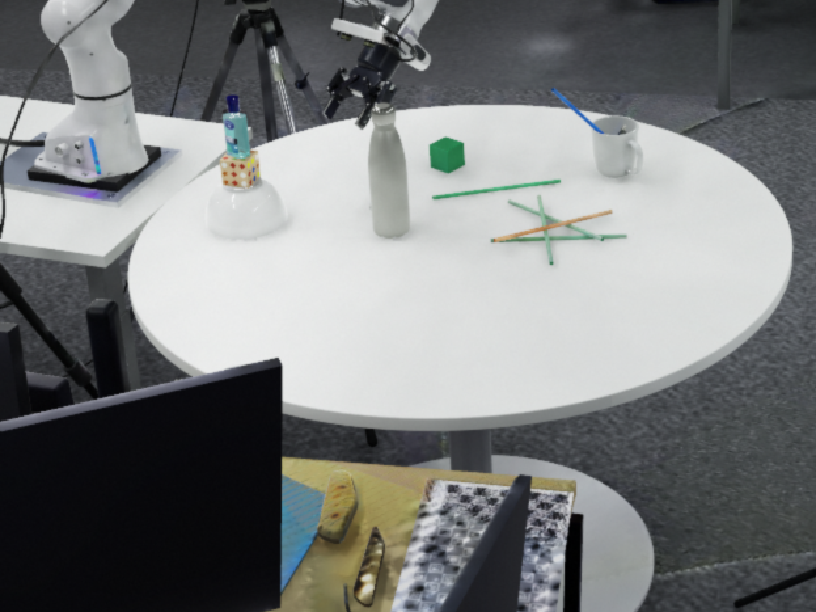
Question: Edge to edge, how wide is the white bowl seen at 228,203? (in m) Answer in JSON.
Answer: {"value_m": 0.1}

Question: How far off is the patterned cube seen at 242,171 from whoever took this picture? (in m) Answer in JSON.
Answer: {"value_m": 3.3}

